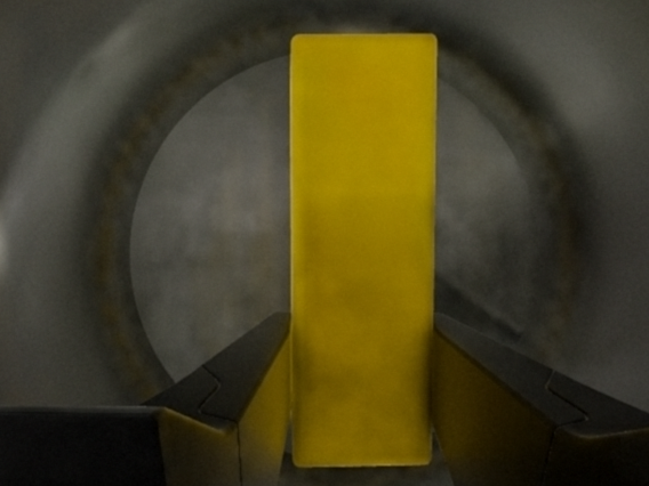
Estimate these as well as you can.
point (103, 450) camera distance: 3.6 cm
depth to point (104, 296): 16.5 cm
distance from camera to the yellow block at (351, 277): 9.6 cm
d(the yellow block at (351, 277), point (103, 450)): 6.5 cm
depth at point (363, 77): 9.7 cm
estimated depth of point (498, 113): 17.6 cm
